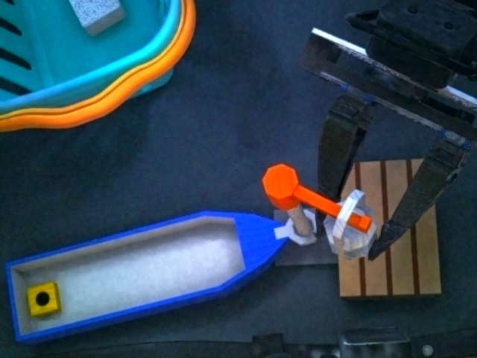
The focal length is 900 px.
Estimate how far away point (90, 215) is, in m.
0.728
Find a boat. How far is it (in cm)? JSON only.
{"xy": [165, 281], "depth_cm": 69.8}
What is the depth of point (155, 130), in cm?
73.7
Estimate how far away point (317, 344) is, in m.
0.670
